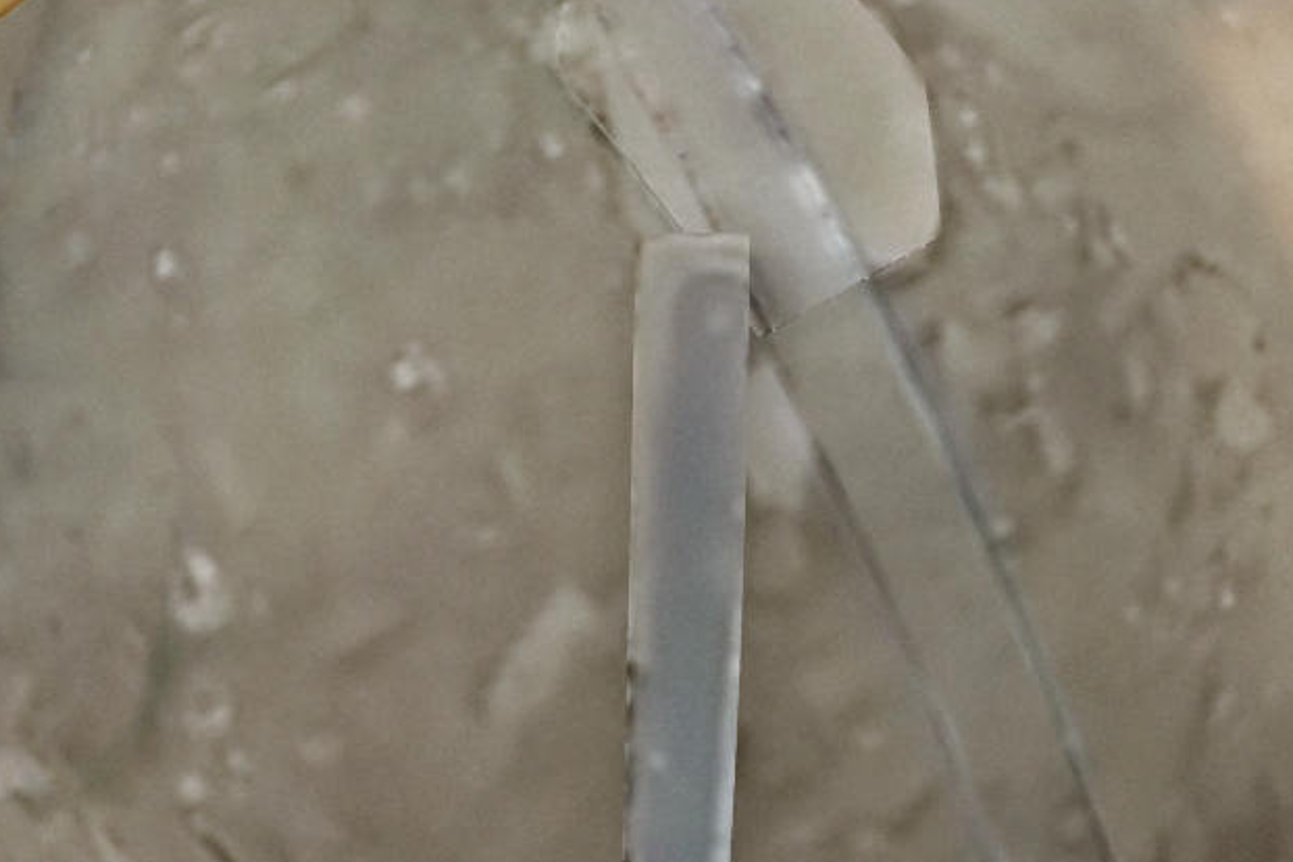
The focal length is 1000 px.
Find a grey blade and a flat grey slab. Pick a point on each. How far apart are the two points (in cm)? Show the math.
Grey blade: at (688, 565), depth: about 10.1 cm
Flat grey slab: at (671, 57), depth: about 9.8 cm
Gap in the image plane: about 5.5 cm
Depth gap = 10.1 - 9.8 = 0.3 cm
Total distance = sqrt(gap in the image plane^2 + depth gap^2) = sqrt(5.5^2 + 0.3^2) = 5.5 cm
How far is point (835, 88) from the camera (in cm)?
9.8
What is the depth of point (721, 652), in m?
0.101
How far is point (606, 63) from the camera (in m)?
0.099
